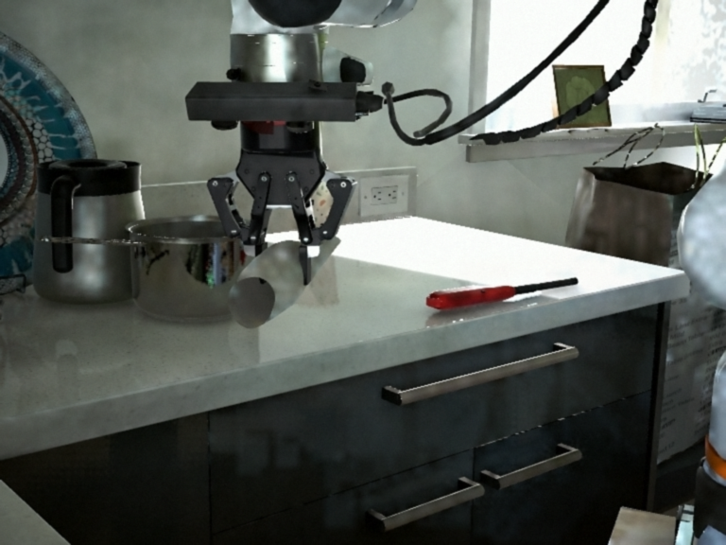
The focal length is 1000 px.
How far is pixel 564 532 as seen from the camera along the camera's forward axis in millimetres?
1496

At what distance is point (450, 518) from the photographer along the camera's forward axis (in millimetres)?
1324

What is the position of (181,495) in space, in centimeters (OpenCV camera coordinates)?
(-19.0, 23.4, 104.4)

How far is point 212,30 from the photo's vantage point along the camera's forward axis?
1.68 meters

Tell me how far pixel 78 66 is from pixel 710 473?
3.791ft

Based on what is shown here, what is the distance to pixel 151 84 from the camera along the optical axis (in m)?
1.63

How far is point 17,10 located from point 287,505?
846mm

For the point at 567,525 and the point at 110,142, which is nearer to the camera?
the point at 567,525

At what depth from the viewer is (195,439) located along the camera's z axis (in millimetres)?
1043

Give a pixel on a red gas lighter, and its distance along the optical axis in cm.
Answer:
(450, 298), 126.4 cm

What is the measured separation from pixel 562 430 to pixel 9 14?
101.4 centimetres

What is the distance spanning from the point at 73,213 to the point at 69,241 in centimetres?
14.1

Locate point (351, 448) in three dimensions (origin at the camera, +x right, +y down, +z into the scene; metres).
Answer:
(-0.014, 0.209, 1.187)

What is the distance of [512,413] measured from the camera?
136.9 centimetres

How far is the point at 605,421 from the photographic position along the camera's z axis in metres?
1.51

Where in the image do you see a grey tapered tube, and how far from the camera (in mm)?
(284,279), 855 mm

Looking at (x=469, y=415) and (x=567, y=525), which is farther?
(x=567, y=525)

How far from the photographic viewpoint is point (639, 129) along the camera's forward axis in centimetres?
243.9

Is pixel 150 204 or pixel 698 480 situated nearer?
pixel 698 480
